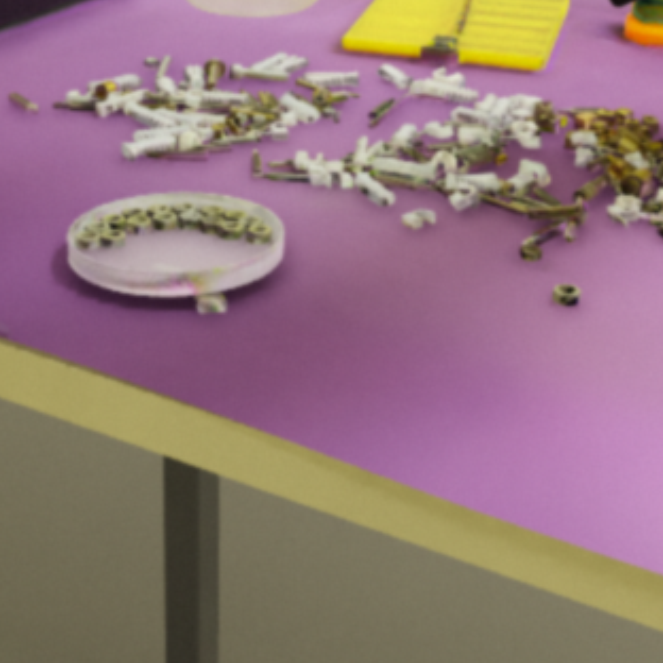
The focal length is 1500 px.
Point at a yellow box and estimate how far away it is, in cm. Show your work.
Pixel: (487, 15)
Endpoints: (359, 17), (558, 35)
Size in the image = √((558 - 359)² + (35 - 17)²) = 200 px
Actual size ≈ 12.3 cm
Distance = focal length · actual size / size in the image = 1500 · 12.3 / 200 = 92.2 cm
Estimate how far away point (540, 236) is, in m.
0.65
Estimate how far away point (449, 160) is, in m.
0.72
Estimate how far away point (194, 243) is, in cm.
64.0
